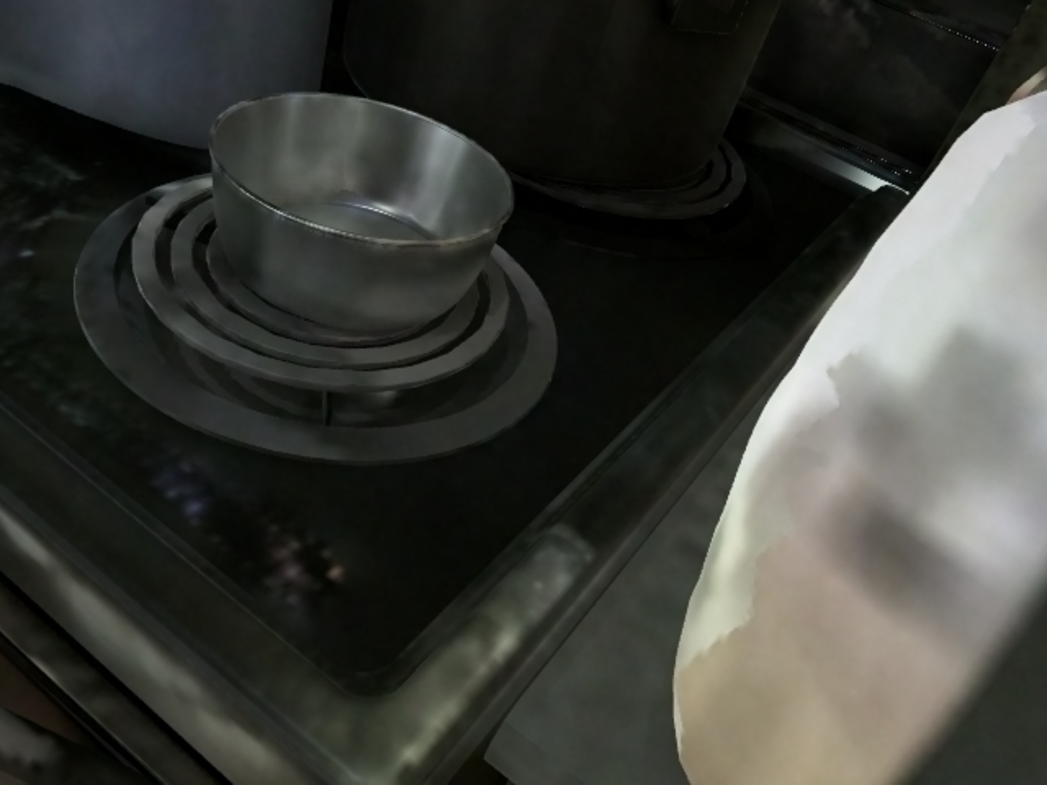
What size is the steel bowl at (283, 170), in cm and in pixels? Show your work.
Actual size ~ 9.7 cm
Edges: (212, 182), (493, 244)
Size in pixels = sqrt((493 - 212)**2 + (244 - 182)**2) = 288 px
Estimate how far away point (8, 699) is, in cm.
29.3
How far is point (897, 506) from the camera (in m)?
0.20
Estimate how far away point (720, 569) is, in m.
0.24
